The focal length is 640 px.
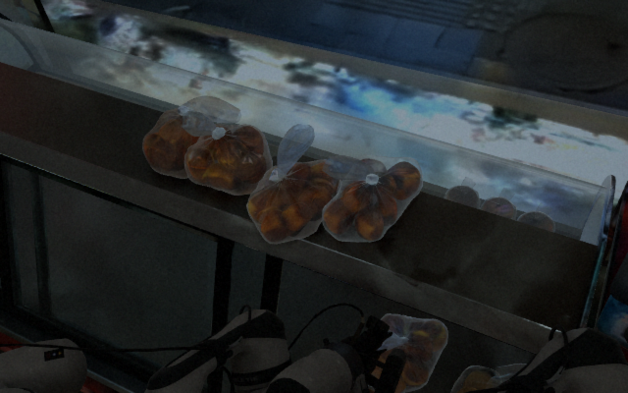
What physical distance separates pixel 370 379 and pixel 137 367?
2.148ft

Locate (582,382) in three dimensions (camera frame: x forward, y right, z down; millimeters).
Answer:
(691, 289, 200)

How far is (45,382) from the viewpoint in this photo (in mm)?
1039

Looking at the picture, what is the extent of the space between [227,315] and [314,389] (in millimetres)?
415

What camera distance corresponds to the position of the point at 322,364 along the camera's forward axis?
979mm

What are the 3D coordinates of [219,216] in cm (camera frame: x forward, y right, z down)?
(118.5, -17.5, 3.7)

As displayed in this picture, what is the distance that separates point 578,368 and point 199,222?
73.7cm

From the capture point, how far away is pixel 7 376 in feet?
3.39

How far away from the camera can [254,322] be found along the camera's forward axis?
3.295 ft

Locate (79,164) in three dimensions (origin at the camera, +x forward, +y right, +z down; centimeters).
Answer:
(129.5, -47.2, -6.4)

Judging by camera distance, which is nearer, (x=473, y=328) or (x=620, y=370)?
(x=620, y=370)

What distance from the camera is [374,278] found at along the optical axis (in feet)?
3.56

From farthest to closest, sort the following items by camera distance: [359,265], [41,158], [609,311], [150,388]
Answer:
[41,158] → [609,311] → [359,265] → [150,388]

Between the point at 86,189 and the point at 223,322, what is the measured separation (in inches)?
15.72

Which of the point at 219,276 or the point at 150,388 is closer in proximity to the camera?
the point at 150,388

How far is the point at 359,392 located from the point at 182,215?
0.47m

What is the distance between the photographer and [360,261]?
108.3cm

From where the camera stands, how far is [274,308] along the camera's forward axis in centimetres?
125.7

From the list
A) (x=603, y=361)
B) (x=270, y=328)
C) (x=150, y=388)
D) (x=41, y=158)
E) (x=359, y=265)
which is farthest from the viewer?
(x=41, y=158)

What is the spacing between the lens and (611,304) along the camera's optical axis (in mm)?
1173

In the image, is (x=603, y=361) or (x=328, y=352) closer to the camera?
(x=603, y=361)

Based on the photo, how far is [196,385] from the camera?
2.923ft

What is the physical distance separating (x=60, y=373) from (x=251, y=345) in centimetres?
32.8
